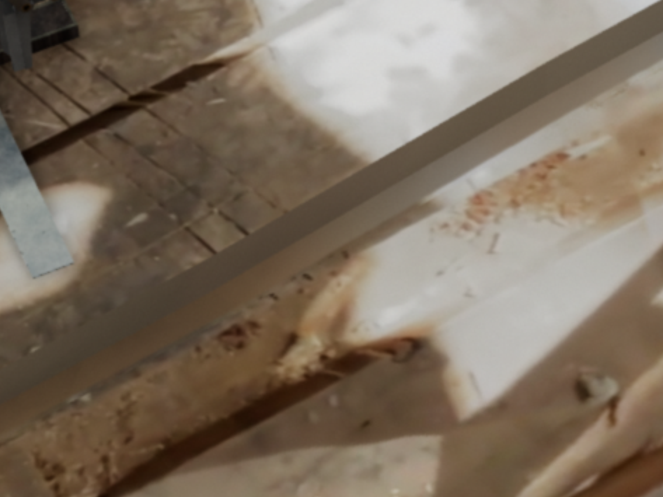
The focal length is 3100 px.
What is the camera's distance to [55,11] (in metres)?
2.047

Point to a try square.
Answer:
[34, 244]

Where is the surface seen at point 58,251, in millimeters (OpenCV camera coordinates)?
(-171, 2, 1943)

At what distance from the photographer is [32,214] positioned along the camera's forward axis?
6.428 ft

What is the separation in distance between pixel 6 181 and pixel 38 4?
0.141 meters

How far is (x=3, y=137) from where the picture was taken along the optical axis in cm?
199.5

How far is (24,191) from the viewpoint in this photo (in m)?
1.970

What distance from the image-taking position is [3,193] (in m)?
1.969

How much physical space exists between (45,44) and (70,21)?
0.88 inches

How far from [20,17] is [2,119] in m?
0.075

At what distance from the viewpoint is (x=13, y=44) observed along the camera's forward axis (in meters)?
1.983

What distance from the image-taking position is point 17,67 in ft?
6.569

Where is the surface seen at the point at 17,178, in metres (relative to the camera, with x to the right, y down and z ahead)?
(-0.200, -0.045, 1.976)

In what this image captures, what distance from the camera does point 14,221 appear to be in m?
1.957
